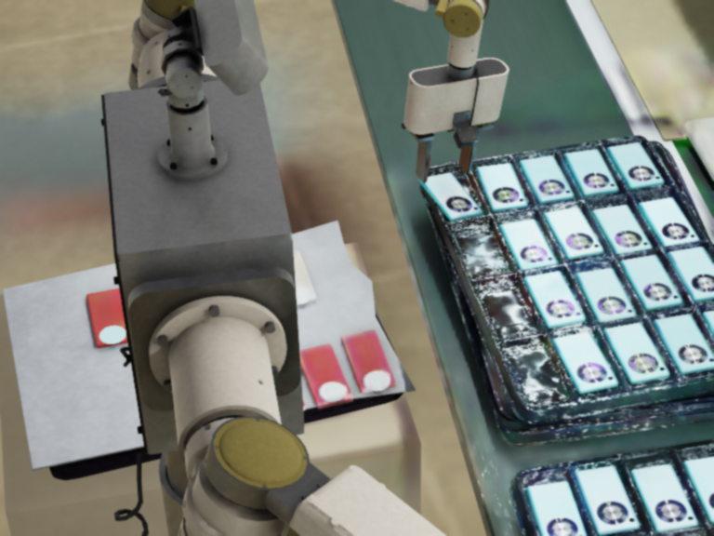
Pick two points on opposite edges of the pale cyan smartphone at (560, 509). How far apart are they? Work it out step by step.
Actual size ~ 5.6 cm
Opposite edges: (535, 518), (576, 504)
Size in the image = sqrt((576 - 535)**2 + (518 - 504)**2) = 43 px
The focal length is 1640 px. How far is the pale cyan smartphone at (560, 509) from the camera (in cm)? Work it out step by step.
Depth = focal length * actual size / size in the image = 1640 * 5.6 / 43 = 213.6 cm
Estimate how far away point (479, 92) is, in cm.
234.5
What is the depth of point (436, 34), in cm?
293.3
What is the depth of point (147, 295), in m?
1.494
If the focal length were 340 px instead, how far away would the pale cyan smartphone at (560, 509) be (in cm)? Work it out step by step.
Depth = focal length * actual size / size in the image = 340 * 5.6 / 43 = 44.3 cm
